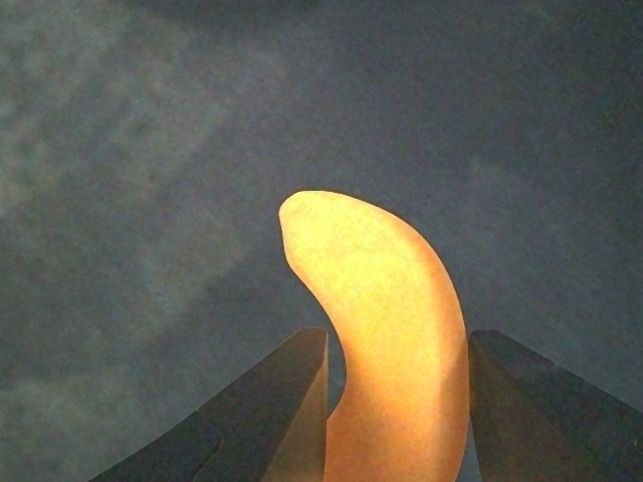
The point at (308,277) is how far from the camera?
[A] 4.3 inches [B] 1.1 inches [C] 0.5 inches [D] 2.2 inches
A
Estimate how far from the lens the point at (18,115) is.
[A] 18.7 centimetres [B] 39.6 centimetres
A
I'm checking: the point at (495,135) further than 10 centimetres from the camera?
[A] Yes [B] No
A
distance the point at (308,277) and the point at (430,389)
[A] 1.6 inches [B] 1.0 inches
B
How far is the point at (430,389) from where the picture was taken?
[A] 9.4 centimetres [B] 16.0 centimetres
A
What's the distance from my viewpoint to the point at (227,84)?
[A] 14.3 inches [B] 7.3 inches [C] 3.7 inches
B
